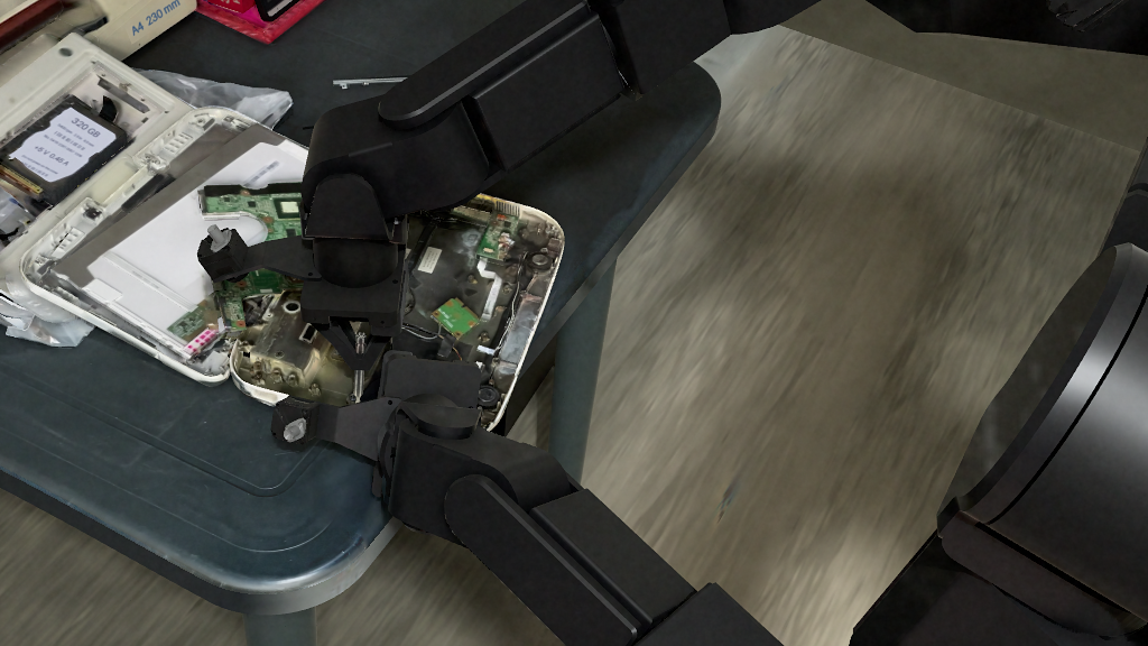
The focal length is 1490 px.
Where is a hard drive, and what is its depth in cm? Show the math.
Position in the image: (71, 130)
Endpoints: (40, 117), (86, 178)
Size in the image = √((86 - 40)² + (178 - 117)²) = 76 px
Real size ≈ 6.8 cm
Distance = focal length · real size / size in the image = 1490 · 6.8 / 76 = 133.3 cm
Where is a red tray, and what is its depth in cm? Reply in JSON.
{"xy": [264, 29], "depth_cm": 148.8}
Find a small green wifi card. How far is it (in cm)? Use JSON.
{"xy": [462, 323], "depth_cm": 120.4}
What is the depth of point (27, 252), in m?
1.174
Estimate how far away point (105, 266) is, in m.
1.181
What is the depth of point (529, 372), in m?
2.099
